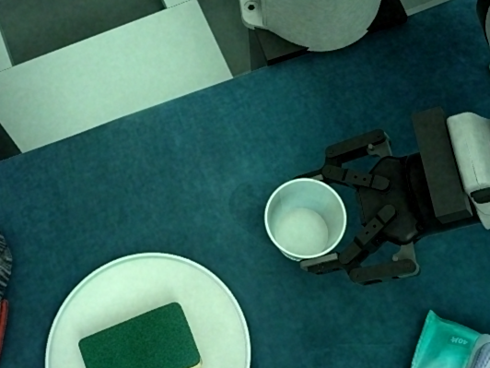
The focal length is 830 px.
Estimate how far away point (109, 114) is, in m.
1.539
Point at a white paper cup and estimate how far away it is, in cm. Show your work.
Position in the image: (309, 219)
Opposite edges: (287, 182), (323, 254)
Span in pixels = √((323 − 287)² + (254 − 182)²) = 80 px
True span ≈ 7.5 cm
Distance = focal length × true span / span in pixels = 830 × 7.5 / 80 = 77.8 cm
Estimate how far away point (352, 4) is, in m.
0.896
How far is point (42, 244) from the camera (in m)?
0.880
